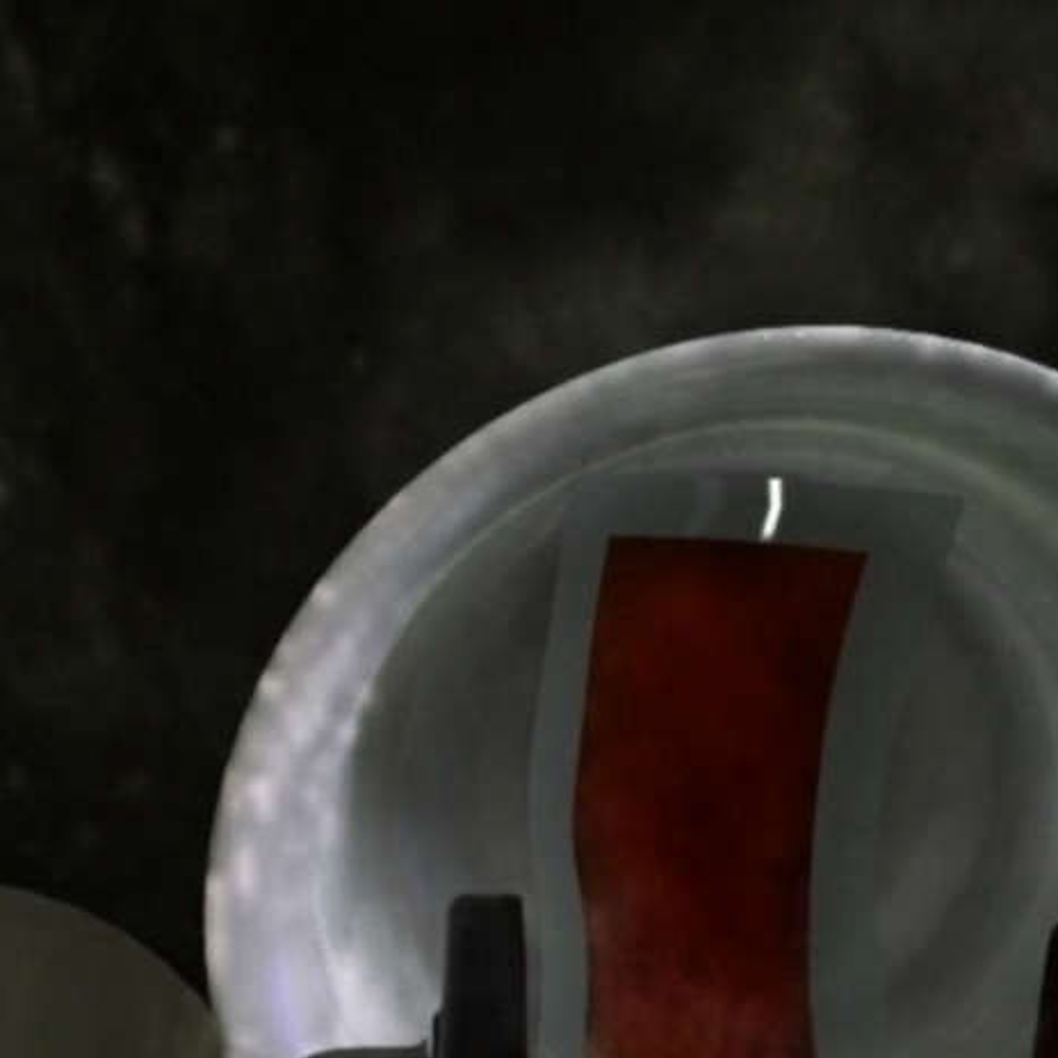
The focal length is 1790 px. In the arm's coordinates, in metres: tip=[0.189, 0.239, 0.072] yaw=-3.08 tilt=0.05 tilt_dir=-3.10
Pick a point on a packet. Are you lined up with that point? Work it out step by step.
Packet: pixel (689, 936)
Where the gripper would land: (692, 817)
Offset right in the image: about 0.001 m
Offset up in the image: about -0.015 m
Image right, in the arm's axes = (cos(yaw), sin(yaw)) = (cos(-3.08), sin(-3.08)) = (-0.998, -0.062)
Image up, in the arm's axes = (-sin(yaw), cos(yaw)) = (0.062, -0.998)
Move = offset right * image right + offset up * image up = 0.001 * (-0.998, -0.062) + (-0.015) * (0.062, -0.998) = (-0.002, 0.015) m
Goal = tip + move = (0.189, 0.239) + (-0.002, 0.015) = (0.187, 0.254) m
Length of the move = sqrt((-0.002)^2 + 0.015^2) = 0.015 m
Lined up (within 0.02 m)? 0.015 < 0.02, so yes
